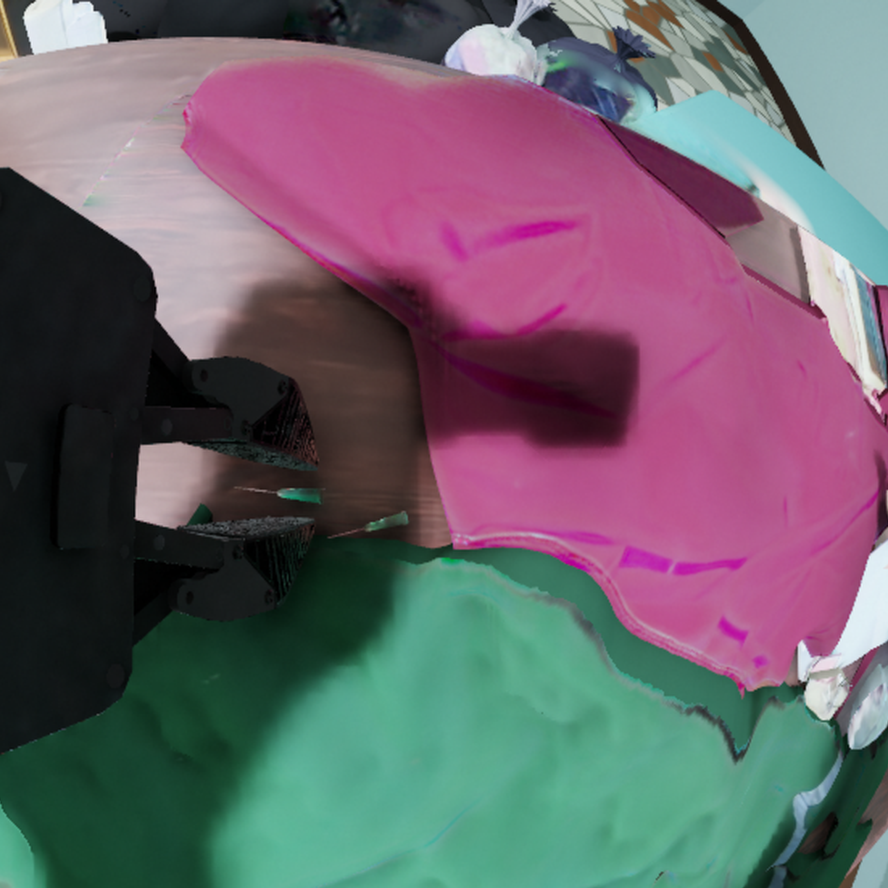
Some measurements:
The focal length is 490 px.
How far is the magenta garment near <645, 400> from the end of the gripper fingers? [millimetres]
166
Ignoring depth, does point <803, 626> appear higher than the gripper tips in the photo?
no
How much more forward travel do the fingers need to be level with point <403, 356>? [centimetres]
2.8
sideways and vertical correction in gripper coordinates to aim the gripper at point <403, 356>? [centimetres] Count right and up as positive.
(3.5, 6.6)
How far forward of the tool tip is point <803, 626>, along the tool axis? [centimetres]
11.3
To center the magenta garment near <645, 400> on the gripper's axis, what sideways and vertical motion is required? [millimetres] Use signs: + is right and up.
(153, 47)
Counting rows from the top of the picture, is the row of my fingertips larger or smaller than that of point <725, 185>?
larger
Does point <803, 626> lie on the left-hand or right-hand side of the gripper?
right
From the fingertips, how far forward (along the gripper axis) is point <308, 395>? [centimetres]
0.5
